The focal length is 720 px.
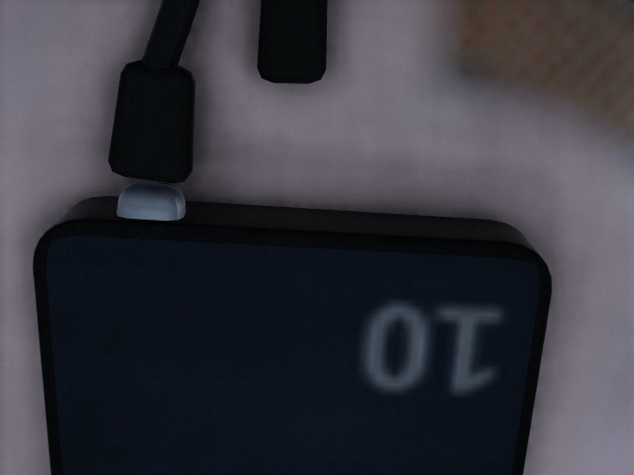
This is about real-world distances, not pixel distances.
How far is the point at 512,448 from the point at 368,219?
4.2cm

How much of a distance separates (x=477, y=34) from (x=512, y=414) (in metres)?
0.056

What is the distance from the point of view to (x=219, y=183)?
0.108 meters

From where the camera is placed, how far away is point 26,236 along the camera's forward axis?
0.109 m

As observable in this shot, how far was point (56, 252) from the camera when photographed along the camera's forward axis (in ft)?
0.318

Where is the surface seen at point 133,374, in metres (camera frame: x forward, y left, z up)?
(0.103, 0.026, -0.019)

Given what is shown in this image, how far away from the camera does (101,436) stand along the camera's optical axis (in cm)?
10.6

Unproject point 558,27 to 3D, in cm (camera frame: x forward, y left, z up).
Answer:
(10.1, -3.4, 2.9)

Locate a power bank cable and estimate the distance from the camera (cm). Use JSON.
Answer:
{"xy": [288, 56], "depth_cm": 9.5}

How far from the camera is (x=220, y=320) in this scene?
0.331ft

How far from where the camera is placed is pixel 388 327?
10.2 centimetres

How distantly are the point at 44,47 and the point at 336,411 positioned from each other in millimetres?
66

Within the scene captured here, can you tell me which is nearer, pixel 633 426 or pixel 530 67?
pixel 530 67

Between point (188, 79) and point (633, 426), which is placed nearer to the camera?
point (188, 79)

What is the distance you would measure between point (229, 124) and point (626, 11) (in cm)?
5.8

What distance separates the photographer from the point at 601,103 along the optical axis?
104 mm

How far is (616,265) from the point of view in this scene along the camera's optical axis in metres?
0.113
